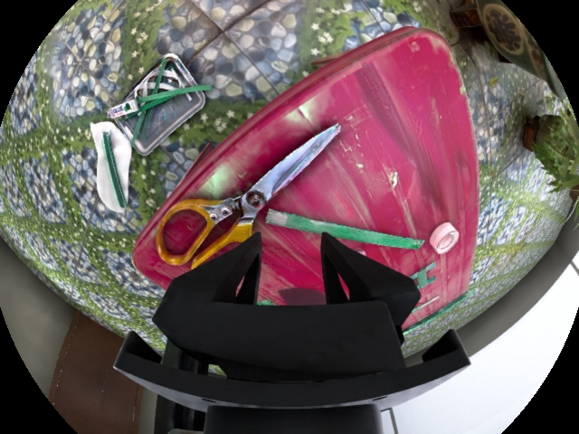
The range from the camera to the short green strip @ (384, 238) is 212 millimetres.
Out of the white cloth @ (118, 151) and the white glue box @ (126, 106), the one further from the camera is the white cloth.
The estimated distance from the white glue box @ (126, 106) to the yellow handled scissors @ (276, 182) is 656 millimetres.
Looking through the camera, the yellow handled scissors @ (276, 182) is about 155 millimetres away.
